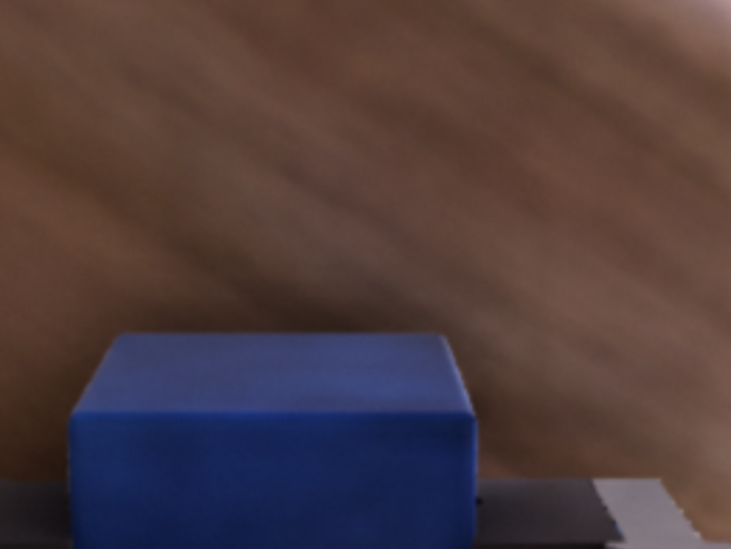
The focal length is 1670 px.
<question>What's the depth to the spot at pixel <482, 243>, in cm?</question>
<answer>roughly 13.8 cm</answer>
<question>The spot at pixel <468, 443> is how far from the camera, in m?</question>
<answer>roughly 0.105 m</answer>
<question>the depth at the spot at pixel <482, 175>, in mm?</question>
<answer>roughly 137 mm</answer>
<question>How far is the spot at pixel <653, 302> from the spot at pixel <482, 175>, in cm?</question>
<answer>roughly 1.8 cm</answer>
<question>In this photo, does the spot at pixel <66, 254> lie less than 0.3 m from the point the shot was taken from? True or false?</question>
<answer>true</answer>
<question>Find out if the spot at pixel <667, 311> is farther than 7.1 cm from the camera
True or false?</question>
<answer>true</answer>
